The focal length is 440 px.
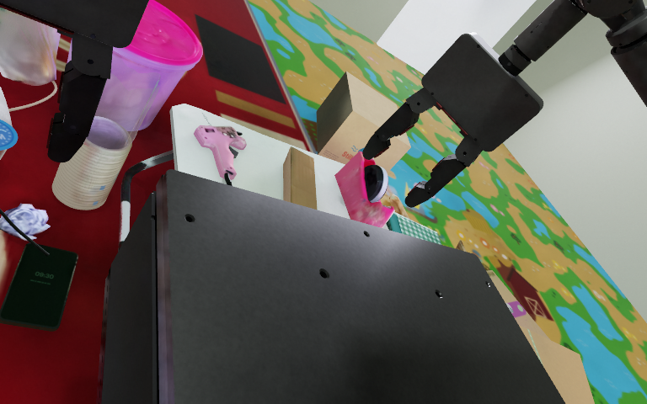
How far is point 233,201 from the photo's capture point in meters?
0.45

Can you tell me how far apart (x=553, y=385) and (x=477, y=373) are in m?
0.16

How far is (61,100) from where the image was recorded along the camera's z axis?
18.89 inches

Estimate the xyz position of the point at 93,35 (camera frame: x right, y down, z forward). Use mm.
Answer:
(-226, -164, 431)

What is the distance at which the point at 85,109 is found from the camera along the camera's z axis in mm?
495

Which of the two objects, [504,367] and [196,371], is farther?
[504,367]

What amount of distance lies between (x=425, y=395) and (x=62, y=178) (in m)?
0.70

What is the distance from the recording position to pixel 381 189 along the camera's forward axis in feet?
3.06

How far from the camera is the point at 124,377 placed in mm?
361

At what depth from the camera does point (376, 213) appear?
90.6 centimetres

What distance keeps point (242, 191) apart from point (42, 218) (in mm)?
483

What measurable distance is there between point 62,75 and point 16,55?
1.769 feet

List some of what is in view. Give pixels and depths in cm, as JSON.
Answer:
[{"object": "pink tape dispenser", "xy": [358, 173], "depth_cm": 97.9}, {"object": "pink glue gun", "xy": [204, 135], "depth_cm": 80.6}, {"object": "crumpled lavender ball", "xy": [32, 225], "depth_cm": 72.1}, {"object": "phone", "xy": [44, 282], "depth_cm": 68.4}]

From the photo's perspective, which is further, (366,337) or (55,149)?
(55,149)

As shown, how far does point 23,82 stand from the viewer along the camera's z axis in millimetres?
884

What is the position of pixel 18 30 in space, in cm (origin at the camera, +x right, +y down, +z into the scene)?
(-61.7, -34.8, 88.7)

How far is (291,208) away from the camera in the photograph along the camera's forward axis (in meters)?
0.50

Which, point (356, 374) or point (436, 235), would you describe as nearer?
point (356, 374)
